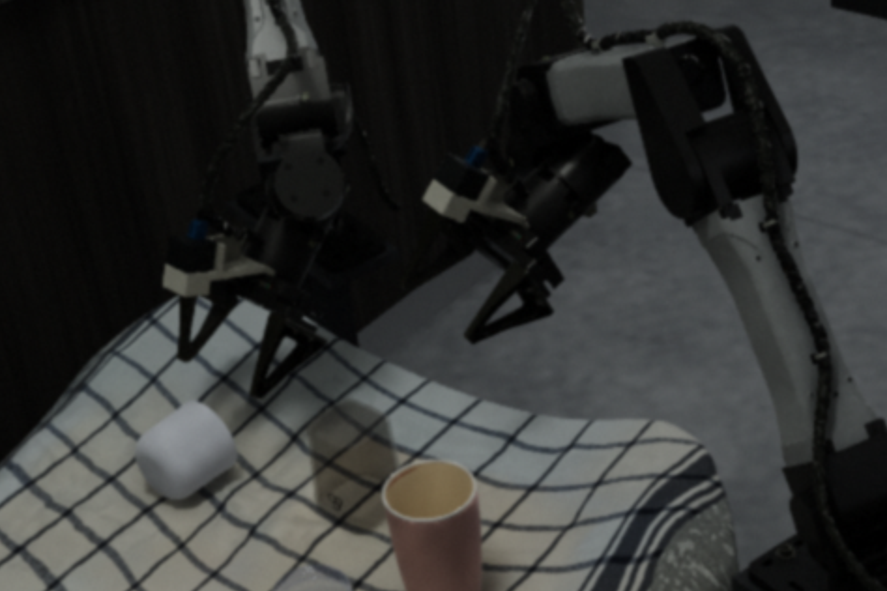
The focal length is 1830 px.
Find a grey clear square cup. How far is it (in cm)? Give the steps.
Pixel: (348, 481)
Edges: (347, 398), (364, 534)
Span in pixels = sqrt((364 - 347)^2 + (534 - 398)^2) = 137 px
Real span: about 11.5 cm
Distance = focal length * real span / span in pixels = 1830 * 11.5 / 137 = 153.6 cm
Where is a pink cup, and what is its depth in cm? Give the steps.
Pixel: (435, 582)
Edges: (398, 566), (482, 551)
Span in pixels = sqrt((482 - 398)^2 + (566 - 551)^2) = 85 px
Real span: about 6.6 cm
Distance = focal length * real span / span in pixels = 1830 * 6.6 / 85 = 142.1 cm
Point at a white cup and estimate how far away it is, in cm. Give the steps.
Pixel: (188, 464)
Edges: (145, 478), (224, 423)
Span in pixels = sqrt((224 - 145)^2 + (478 - 423)^2) = 96 px
Real span: about 8.3 cm
Distance = focal length * real span / span in pixels = 1830 * 8.3 / 96 = 158.2 cm
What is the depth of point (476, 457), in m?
1.603
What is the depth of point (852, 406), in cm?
132.4
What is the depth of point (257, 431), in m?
1.657
